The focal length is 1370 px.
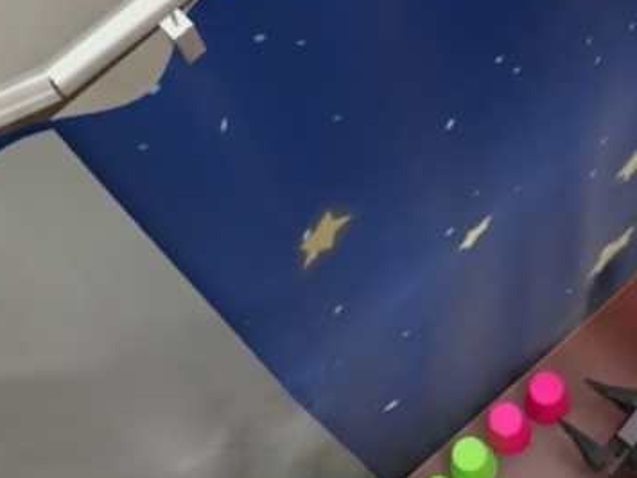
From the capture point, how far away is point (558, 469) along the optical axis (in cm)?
172.8

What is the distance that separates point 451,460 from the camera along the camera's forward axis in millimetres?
1753

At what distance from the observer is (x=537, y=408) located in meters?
1.700

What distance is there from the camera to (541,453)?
1.738m

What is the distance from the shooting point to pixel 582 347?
1.774m

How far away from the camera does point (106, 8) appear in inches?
108.26

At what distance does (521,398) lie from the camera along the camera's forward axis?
1766 mm

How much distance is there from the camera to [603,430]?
5.690 ft
